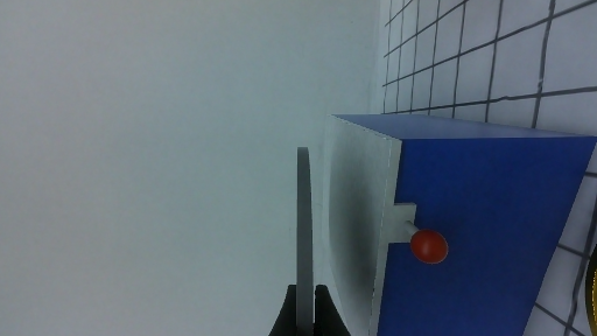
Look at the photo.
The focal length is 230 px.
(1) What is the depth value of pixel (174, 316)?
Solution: Approx. 19.9 in.
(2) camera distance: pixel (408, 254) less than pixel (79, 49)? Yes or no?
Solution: Yes.
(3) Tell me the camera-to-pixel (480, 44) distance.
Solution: Approx. 7.9 in.
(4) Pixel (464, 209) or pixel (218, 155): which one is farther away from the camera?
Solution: Pixel (218, 155).
